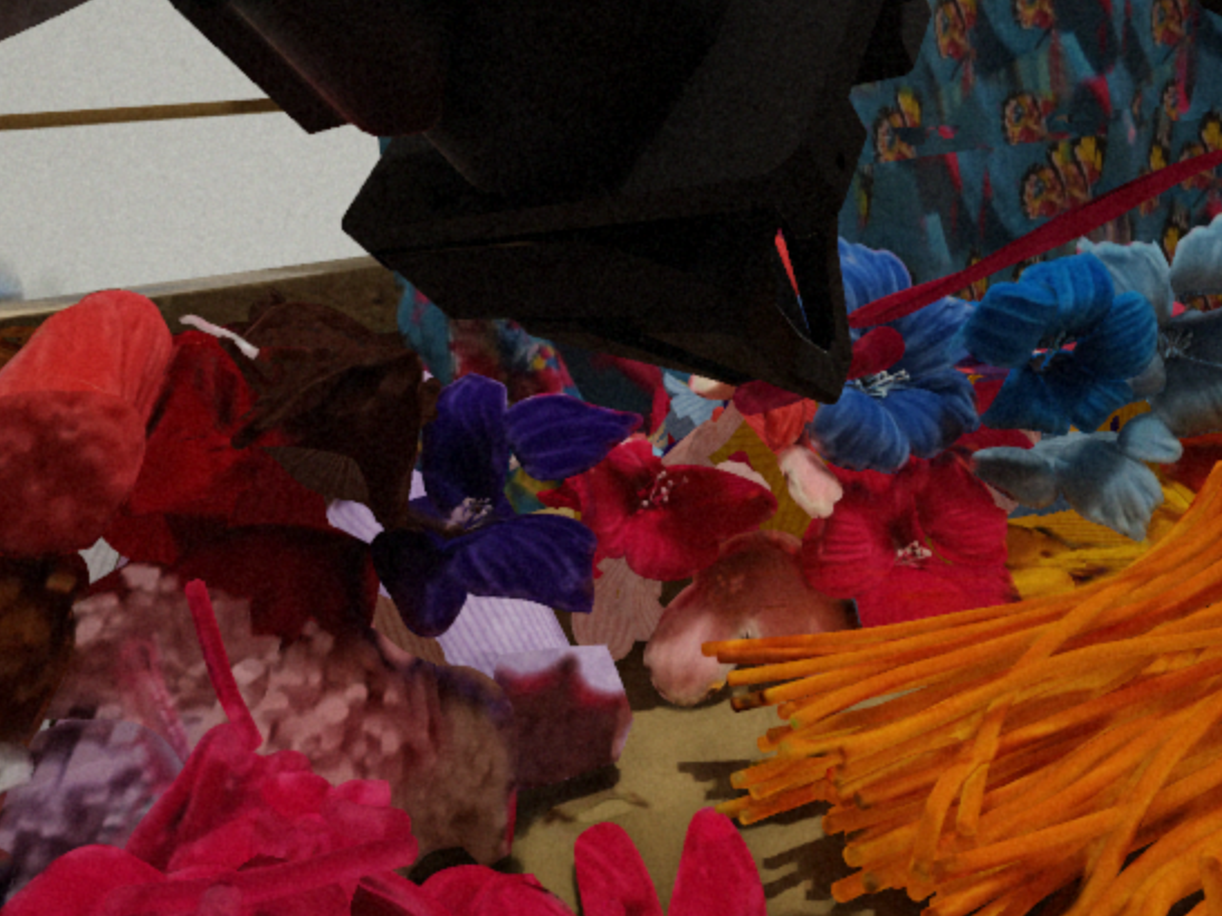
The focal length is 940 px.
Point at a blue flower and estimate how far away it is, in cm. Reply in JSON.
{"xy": [1046, 398], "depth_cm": 45.8}
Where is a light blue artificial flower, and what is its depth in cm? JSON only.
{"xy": [1207, 371], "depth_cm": 49.1}
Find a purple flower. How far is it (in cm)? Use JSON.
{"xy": [470, 447], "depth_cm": 36.1}
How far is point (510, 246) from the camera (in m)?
0.164
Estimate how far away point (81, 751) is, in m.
0.283
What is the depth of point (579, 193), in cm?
14.0
